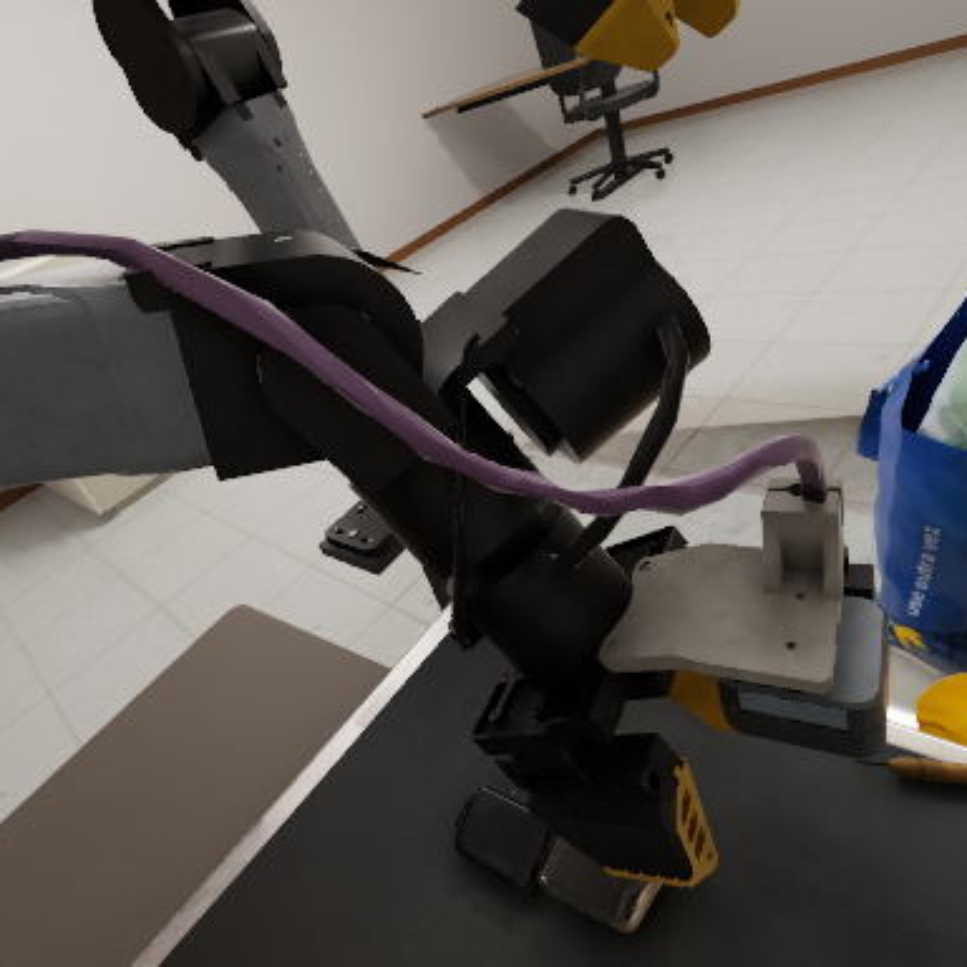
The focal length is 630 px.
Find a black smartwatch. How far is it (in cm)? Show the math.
Pixel: (522, 847)
Endpoints: (460, 815), (543, 857)
Span in pixels = sqrt((543 - 460)^2 + (857 - 815)^2) = 93 px
Real span ≈ 4.5 cm
Distance from the camera = focal length * real span / span in pixels = 630 * 4.5 / 93 = 30.5 cm
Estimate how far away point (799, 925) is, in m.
0.256
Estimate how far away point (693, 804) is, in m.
0.223
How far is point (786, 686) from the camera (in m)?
0.173
